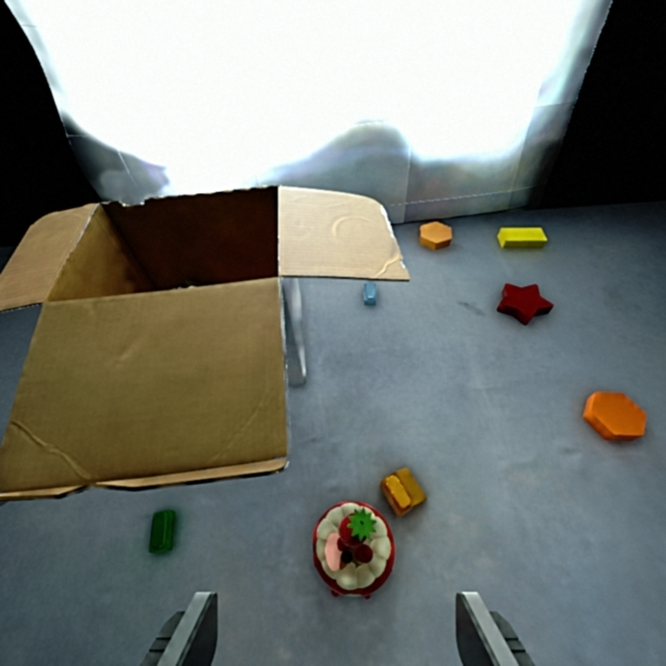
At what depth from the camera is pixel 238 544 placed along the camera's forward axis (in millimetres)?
307

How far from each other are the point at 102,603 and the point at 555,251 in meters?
0.666

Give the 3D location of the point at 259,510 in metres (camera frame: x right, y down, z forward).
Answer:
(-0.068, 0.165, 0.323)

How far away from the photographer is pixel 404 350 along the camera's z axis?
0.422 m

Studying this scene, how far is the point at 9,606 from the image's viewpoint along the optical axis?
0.943 ft

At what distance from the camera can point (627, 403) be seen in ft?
1.152

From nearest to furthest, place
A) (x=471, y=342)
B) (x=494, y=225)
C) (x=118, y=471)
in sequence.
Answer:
(x=118, y=471)
(x=471, y=342)
(x=494, y=225)

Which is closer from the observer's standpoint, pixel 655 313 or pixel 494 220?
pixel 655 313

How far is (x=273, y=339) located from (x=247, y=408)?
1.96 inches

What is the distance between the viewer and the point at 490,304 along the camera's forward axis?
45.9cm

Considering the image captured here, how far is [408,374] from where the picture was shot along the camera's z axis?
40.2 centimetres

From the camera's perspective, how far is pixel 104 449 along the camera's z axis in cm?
21.3

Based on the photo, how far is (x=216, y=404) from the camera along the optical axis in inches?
8.82

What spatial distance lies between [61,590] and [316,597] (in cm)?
21.7

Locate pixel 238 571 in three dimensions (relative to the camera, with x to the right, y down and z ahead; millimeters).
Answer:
(-81, 203, 295)

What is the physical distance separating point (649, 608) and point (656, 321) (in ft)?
1.052

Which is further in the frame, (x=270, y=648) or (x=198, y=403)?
(x=270, y=648)

